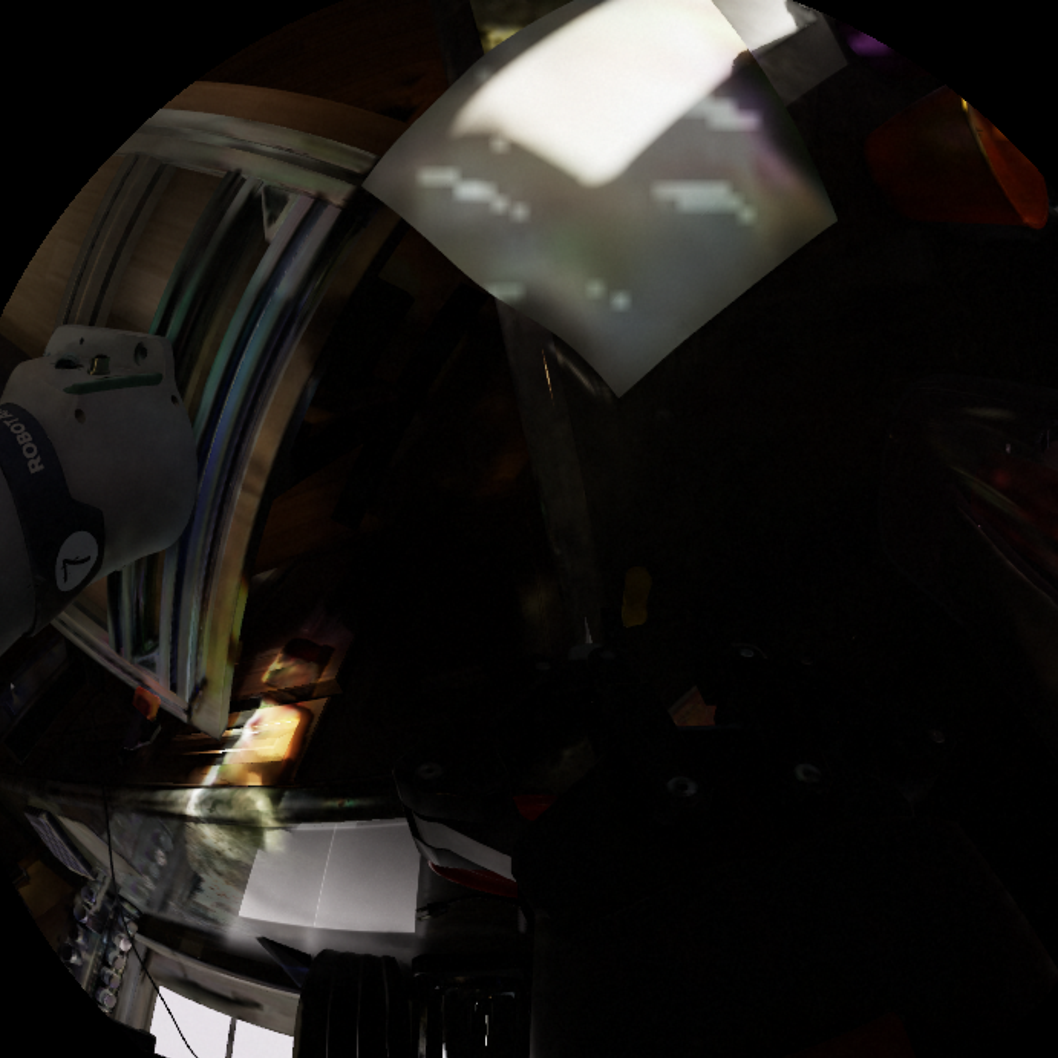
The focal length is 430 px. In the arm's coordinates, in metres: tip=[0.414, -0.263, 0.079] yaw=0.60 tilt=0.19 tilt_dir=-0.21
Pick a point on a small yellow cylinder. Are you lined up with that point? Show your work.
Small yellow cylinder: pixel (640, 581)
Spot straight below the gripper: (629, 591)
Error right in the image ≈ 0.005 m
Error up in the image ≈ 0.005 m
Image right, in the arm's axes = (cos(yaw), sin(yaw)) = (cos(0.60), sin(0.60)) = (0.825, 0.565)
Image up, in the arm's axes = (-sin(yaw), cos(yaw)) = (-0.565, 0.825)
Move = error right × image right + error up × image up = 0.005 × (0.825, 0.565) + 0.005 × (-0.565, 0.825) = (0.001, 0.007) m
New position = tip + move = (0.414, -0.263) + (0.001, 0.007) = (0.415, -0.256) m
Length of the move = √(0.001² + 0.007²) = 0.007 m
Lined up (within 0.02 m)? 0.007 < 0.02, so yes
